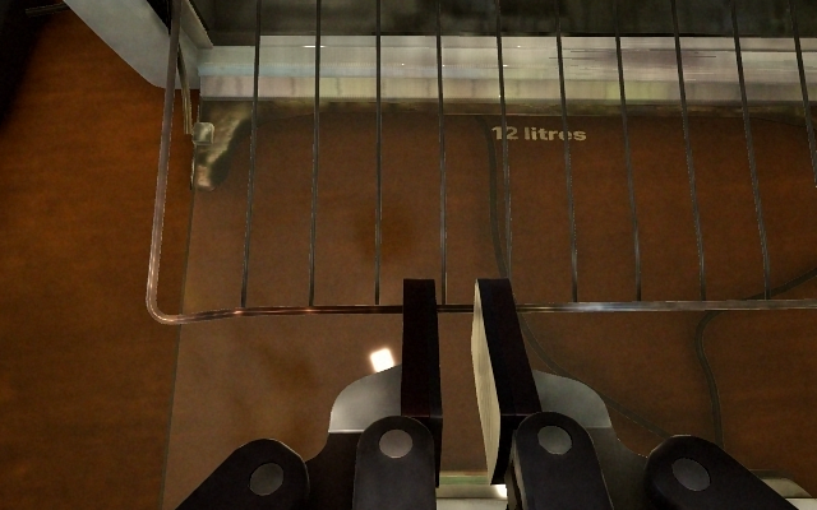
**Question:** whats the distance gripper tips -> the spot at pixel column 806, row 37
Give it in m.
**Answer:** 0.212

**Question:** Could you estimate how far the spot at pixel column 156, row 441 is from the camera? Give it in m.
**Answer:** 0.242

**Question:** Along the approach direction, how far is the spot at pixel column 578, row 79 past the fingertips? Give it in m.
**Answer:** 0.134

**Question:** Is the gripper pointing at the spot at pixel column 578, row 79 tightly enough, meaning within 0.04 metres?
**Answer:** No.

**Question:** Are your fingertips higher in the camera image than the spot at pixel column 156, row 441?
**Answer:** Yes.

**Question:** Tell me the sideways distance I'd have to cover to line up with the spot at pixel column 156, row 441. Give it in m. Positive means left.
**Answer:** 0.112

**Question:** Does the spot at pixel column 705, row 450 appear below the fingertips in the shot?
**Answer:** Yes.

